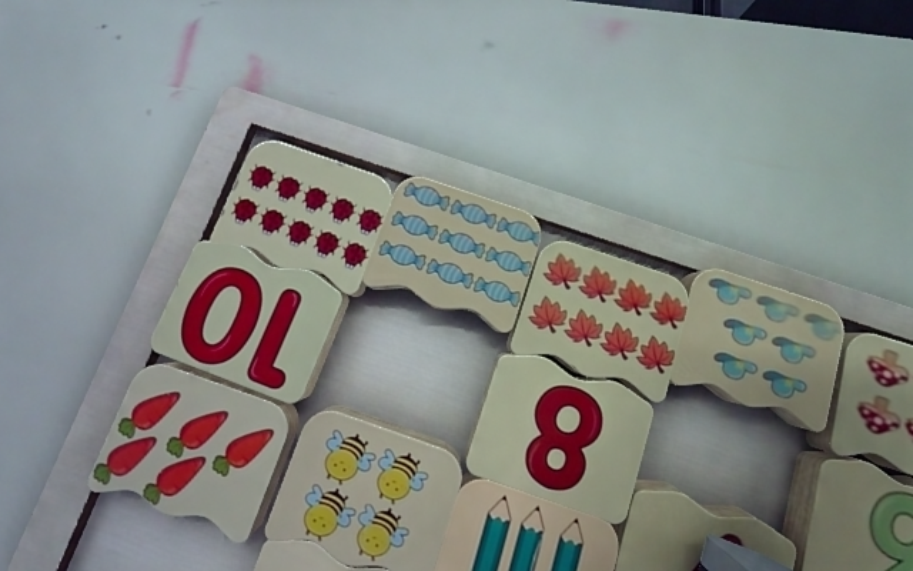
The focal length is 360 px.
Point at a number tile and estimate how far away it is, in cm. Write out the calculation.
Pixel: (589, 443)
Endpoints: (479, 407), (640, 461)
Size in the image = √((640 - 479)² + (461 - 407)²) = 170 px
Actual size ≈ 3.6 cm
Distance from the camera = focal length × actual size / size in the image = 360 × 3.6 / 170 = 7.6 cm
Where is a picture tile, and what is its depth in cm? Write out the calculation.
Pixel: (314, 216)
Endpoints: (234, 185), (376, 240)
Size in the image = √((376 - 234)² + (240 - 185)²) = 152 px
Actual size ≈ 3.5 cm
Distance from the camera = focal length × actual size / size in the image = 360 × 3.5 / 152 = 8.3 cm
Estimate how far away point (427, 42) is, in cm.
9.8
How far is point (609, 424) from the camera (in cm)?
7.8
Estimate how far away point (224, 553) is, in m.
0.080
